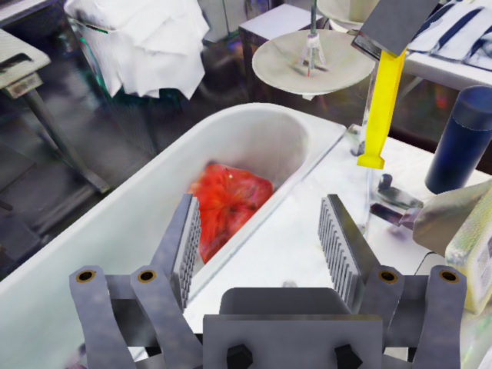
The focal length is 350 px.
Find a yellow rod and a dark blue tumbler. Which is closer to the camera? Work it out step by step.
Yellow rod: at (383, 98), depth ≈ 18.1 cm
Dark blue tumbler: at (447, 164), depth ≈ 58.3 cm
Compare the depths: 18.1 < 58.3
Closer to the camera: yellow rod
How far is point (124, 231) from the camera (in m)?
0.807
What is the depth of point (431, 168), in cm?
62.3
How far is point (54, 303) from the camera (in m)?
0.734
